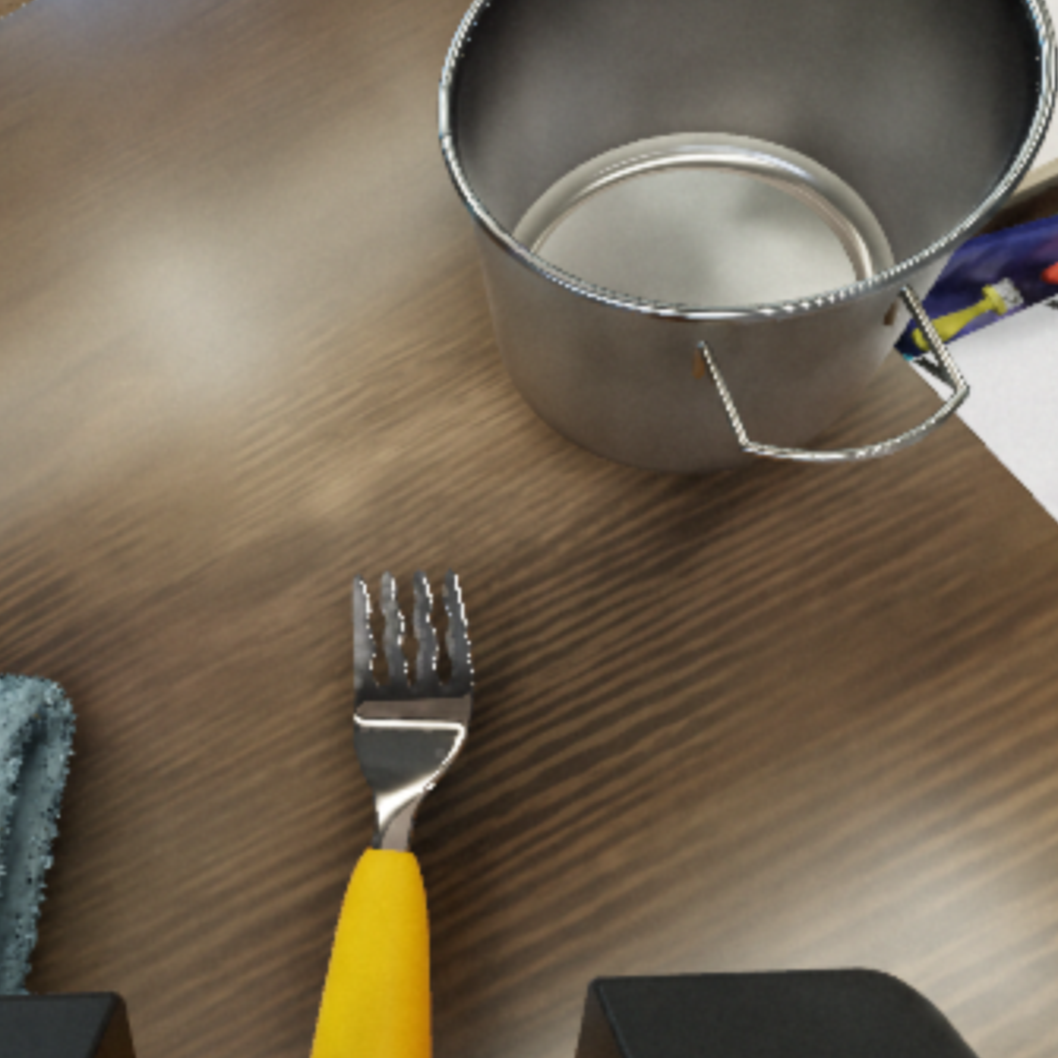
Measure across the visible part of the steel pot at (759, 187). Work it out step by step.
Actual size ≈ 7.4 cm
Edge pixels: (473, 222), (988, 222)
Apparent size = 988 − 473 = 515 px
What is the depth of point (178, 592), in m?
0.198
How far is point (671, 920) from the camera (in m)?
0.155
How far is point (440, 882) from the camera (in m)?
0.165
